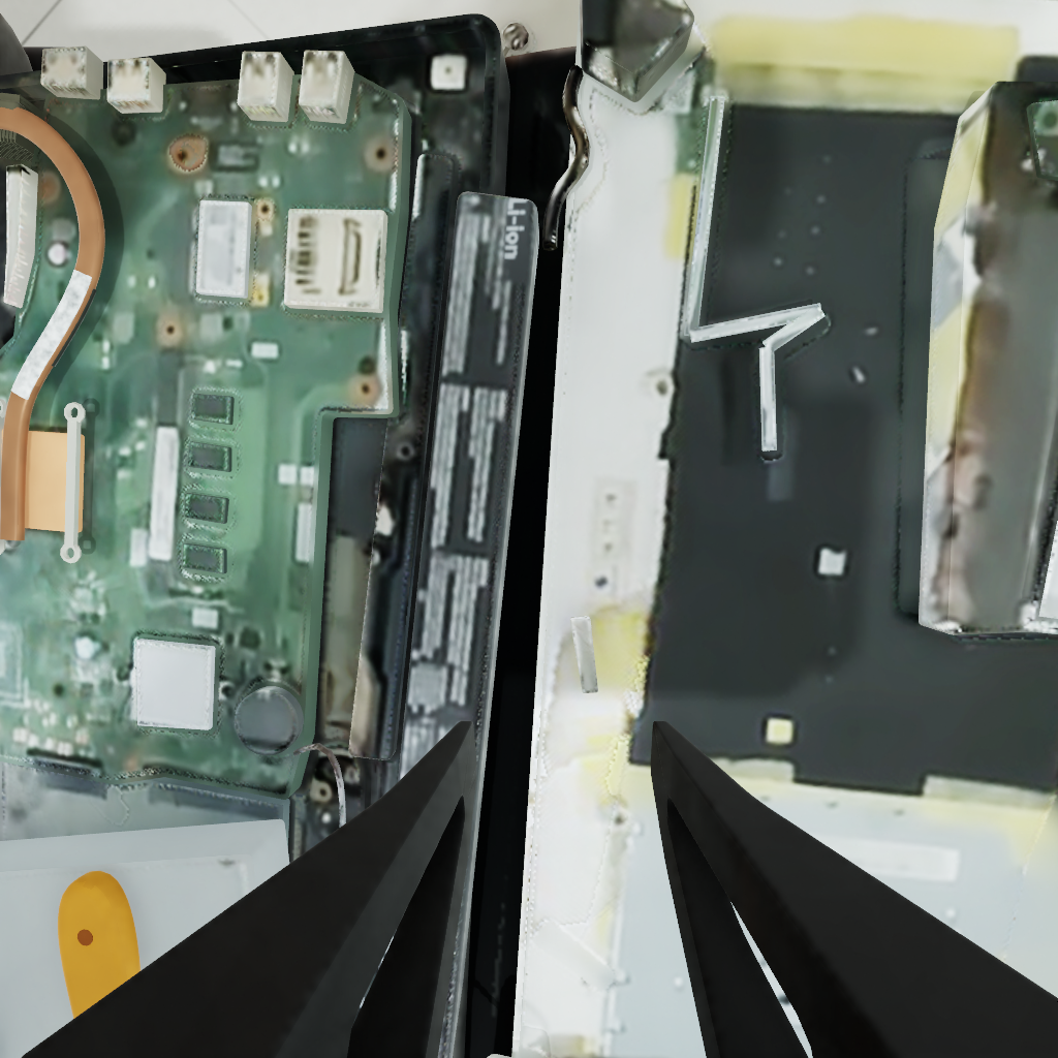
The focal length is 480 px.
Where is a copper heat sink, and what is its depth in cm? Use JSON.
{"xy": [52, 471], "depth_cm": 14.3}
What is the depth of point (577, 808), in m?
0.143
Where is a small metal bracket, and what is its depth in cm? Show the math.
Position in the image: (584, 627)
Edge pixels: (579, 615), (588, 693)
Span in pixels = √((588 - 579)² + (693 - 615)²) = 79 px
True span ≈ 2.2 cm
Distance = focal length × true span / span in pixels = 480 × 2.2 / 79 = 13.4 cm
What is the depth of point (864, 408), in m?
0.135
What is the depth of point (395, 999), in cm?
7.4
